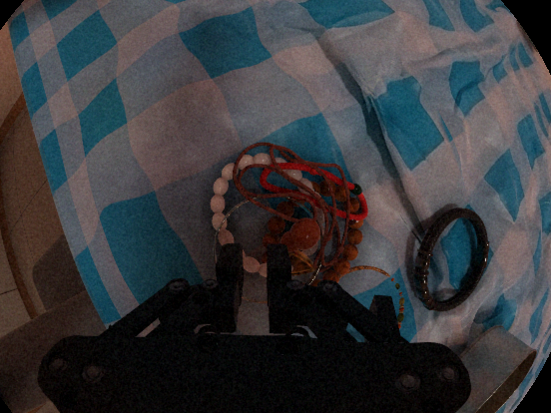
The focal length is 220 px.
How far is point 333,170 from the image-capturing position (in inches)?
5.50

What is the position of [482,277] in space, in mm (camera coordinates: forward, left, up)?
(118, -172, -56)

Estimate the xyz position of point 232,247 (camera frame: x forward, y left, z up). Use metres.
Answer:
(0.083, 0.017, -0.016)

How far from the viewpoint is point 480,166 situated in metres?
0.143

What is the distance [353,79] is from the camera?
0.125 m

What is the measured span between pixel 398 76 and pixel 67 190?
0.254 m

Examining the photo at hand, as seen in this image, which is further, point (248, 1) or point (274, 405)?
point (248, 1)

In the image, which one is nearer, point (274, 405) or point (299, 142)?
point (274, 405)

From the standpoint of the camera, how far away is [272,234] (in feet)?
0.405

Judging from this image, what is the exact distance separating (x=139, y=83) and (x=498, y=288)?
0.346m

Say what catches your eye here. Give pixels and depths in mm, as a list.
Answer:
- brown bead bracelet [353,238]: 128 mm
- red braided string bracelet [358,191]: 128 mm
- dark red cord necklace [306,230]: 102 mm
- white bead bracelet [219,192]: 116 mm
- dark braided bangle [441,305]: 115 mm

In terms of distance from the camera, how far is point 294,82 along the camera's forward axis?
0.122 meters

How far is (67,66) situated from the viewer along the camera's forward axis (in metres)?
0.097

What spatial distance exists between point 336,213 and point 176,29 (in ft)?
0.553

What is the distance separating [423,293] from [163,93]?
0.204 meters

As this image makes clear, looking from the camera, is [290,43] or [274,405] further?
[290,43]

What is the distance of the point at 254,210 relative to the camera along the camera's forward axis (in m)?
0.126

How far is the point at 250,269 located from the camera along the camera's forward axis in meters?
0.114
